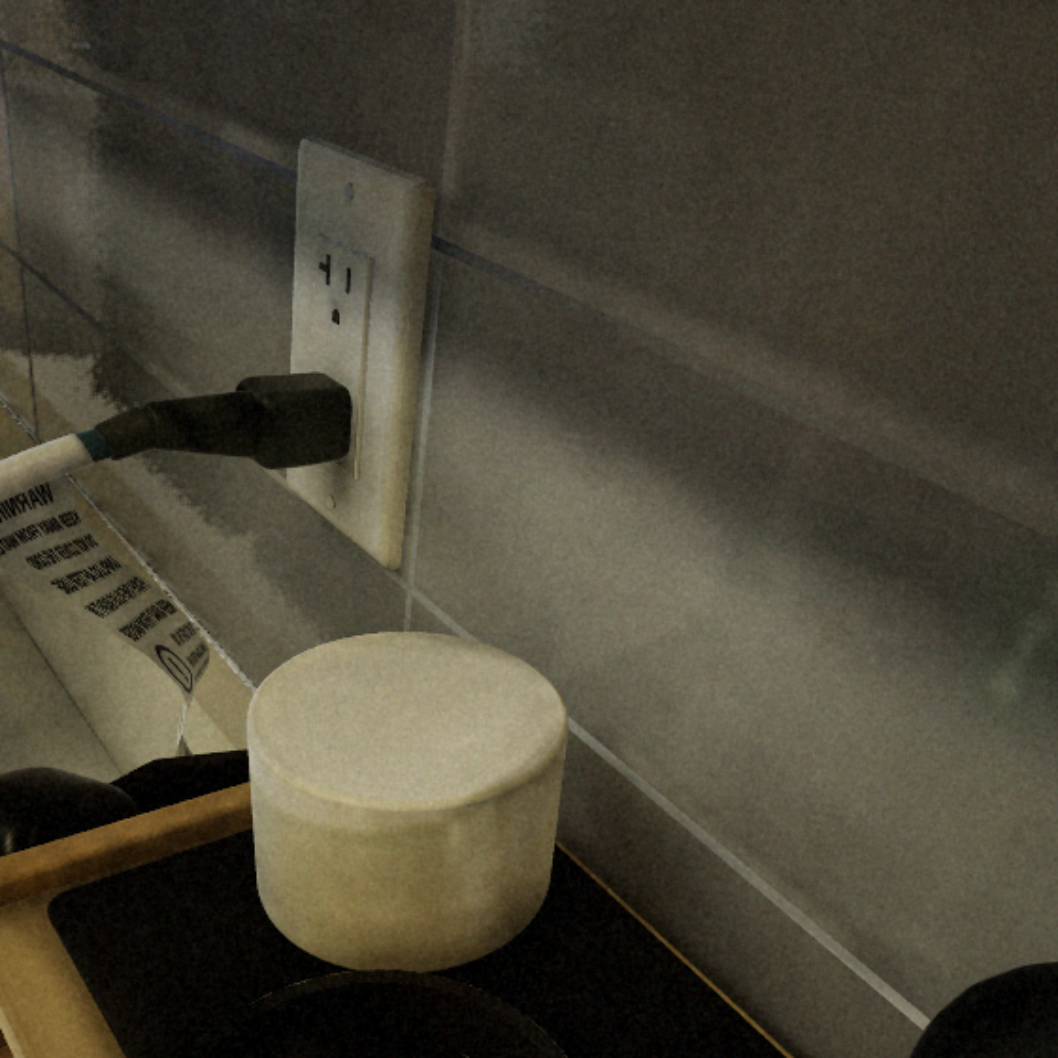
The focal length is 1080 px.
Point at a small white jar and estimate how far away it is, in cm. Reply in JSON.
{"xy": [425, 779], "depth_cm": 19.5}
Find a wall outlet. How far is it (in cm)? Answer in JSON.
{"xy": [364, 346], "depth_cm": 31.5}
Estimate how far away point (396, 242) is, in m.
0.29
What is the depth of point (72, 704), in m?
0.58
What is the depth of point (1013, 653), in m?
0.19
